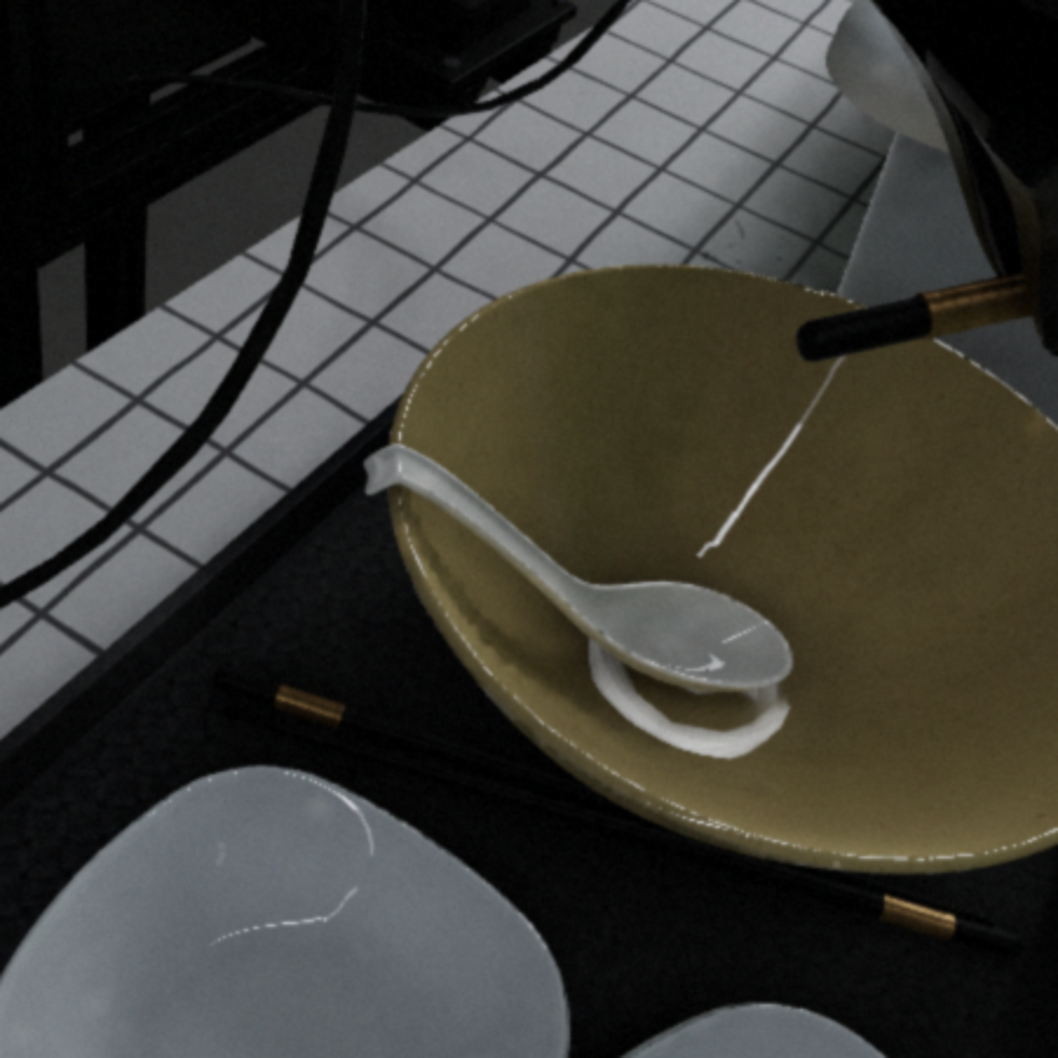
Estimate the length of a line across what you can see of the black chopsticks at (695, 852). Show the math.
Actual span ~ 23.5 cm
Endpoints: (223, 712), (1022, 949)
Span in pixels = sqrt((1022 - 223)**2 + (949 - 712)**2) = 833 px
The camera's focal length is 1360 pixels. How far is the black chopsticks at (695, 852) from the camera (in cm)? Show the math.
Distance from the camera = focal length * actual span / span in pixels = 1360 * 23.5 / 833 = 38.4 cm
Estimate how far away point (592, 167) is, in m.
0.620
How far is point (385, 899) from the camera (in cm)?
35.2
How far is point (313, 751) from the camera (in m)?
0.397
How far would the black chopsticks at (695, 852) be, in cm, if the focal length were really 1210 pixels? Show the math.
Distance from the camera = focal length * actual span / span in pixels = 1210 * 23.5 / 833 = 34.1 cm
